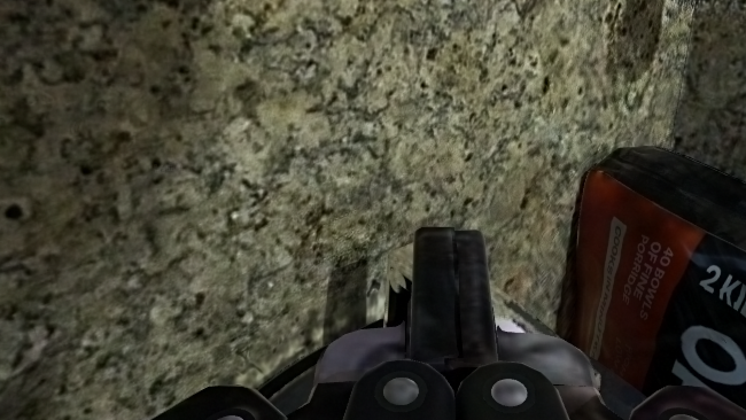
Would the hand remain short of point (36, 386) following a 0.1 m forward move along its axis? Yep.
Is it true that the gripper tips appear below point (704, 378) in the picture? Nope.
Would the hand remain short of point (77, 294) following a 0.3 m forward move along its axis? Nope.
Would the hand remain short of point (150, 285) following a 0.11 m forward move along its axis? Yep.
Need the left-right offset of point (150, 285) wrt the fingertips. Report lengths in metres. 0.136 m left.
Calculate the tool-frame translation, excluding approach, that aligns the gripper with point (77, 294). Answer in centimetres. 15.8 cm left, 10.5 cm down.
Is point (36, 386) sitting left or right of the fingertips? Left.
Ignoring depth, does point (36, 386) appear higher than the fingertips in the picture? Nope.
